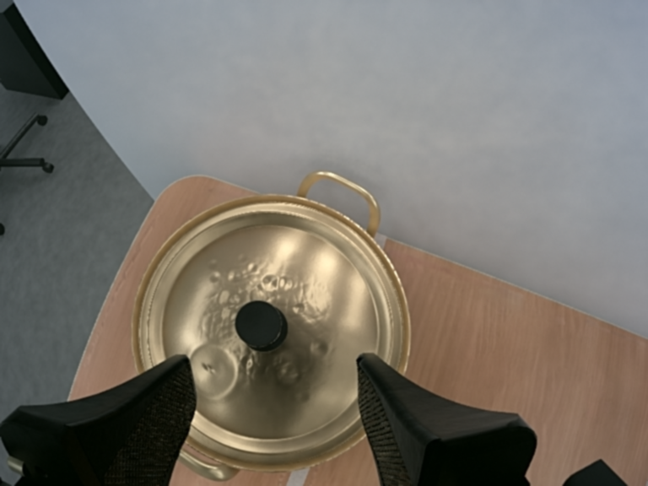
> How much distance lies between the gold pot seen at 375,226 and the spot at 540,229, point to point?
A. 11.2 centimeters
B. 31.1 centimeters
C. 22.2 centimeters
D. 15.8 centimeters
A
> Which is nearer to us in this shot, the spot at 37,370 or the gold pot seen at 375,226?
A. the spot at 37,370
B. the gold pot seen at 375,226
B
> Could you estimate how far the spot at 498,275 is from the camera?
A. 52.1 centimeters
B. 27.5 centimeters
C. 98.9 centimeters
D. 14.5 centimeters
B
> Along the camera's depth axis, how much farther is the spot at 356,202 than the spot at 353,238?
A. 6.5 centimeters
B. 4.2 centimeters
B
> Along the viewing direction, how far away is the spot at 289,216?
A. 21.3 centimeters
B. 13.7 centimeters
A
> Where along the depth axis is the spot at 285,324, counting from the camera?
A. 39.3 centimeters
B. 26.6 centimeters
C. 18.1 centimeters
C
> Distance of the spot at 540,229 from the lens?
A. 32.0 centimeters
B. 18.9 centimeters
C. 11.2 centimeters
D. 54.0 centimeters
B
